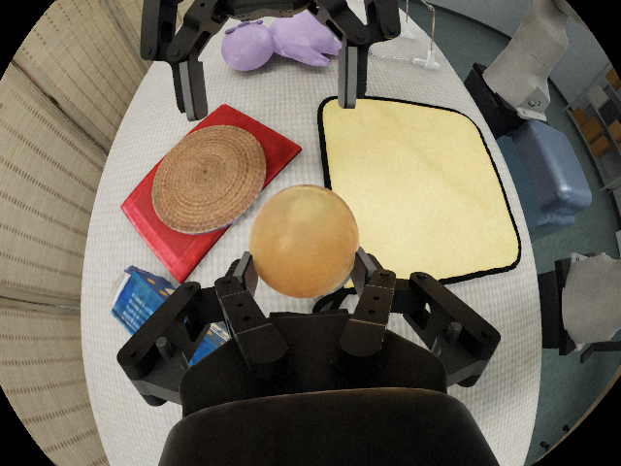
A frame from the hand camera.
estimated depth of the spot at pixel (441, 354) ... 3 inches
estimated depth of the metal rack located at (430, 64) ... 14 inches
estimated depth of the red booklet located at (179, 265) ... 9 inches
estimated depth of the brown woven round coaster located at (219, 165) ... 11 inches
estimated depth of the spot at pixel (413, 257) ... 10 inches
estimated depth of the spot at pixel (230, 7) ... 3 inches
